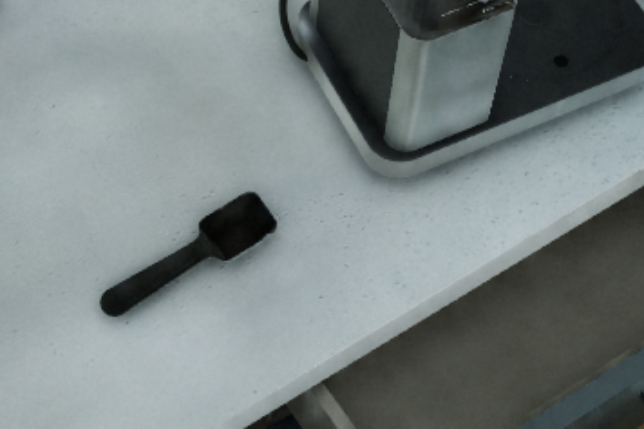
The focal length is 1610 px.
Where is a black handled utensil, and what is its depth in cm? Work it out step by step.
Pixel: (246, 225)
Edges: (103, 310), (267, 208)
Apparent span = √((267 − 103)² + (310 − 208)²) = 193 px
Physical span ≈ 15.1 cm
Depth = focal length × physical span / apparent span = 1610 × 15.1 / 193 = 126.0 cm
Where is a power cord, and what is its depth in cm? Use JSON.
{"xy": [281, 2], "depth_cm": 136.0}
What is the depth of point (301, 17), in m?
1.343
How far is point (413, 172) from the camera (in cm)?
128.7
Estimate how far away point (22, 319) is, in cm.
124.5
